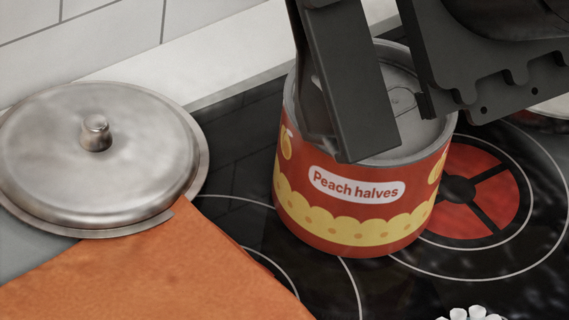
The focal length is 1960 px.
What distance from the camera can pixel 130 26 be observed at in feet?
2.62

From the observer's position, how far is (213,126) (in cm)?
78.5

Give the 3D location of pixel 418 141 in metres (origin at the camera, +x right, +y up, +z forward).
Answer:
(0.050, 0.007, 0.726)

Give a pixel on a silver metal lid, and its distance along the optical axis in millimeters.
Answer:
[139,142], 758 millimeters

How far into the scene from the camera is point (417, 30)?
1.988 ft

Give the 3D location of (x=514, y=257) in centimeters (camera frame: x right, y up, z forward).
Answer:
(8.9, -3.8, 75.6)

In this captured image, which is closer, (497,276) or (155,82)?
(497,276)

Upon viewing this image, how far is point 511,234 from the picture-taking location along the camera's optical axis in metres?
0.76

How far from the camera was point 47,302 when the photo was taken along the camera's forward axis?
70.9 centimetres

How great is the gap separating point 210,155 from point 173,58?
58 mm

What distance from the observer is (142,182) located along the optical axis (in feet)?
2.44

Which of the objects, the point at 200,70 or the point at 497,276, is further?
the point at 200,70

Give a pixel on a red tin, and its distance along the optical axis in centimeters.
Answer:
(374, 219), 72.9 centimeters

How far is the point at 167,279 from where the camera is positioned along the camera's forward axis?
723 mm

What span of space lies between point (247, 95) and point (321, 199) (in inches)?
3.42

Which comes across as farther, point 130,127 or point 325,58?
point 130,127

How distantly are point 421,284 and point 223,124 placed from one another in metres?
0.11

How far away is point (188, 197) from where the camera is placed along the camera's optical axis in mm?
748

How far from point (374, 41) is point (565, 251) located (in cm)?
11.1
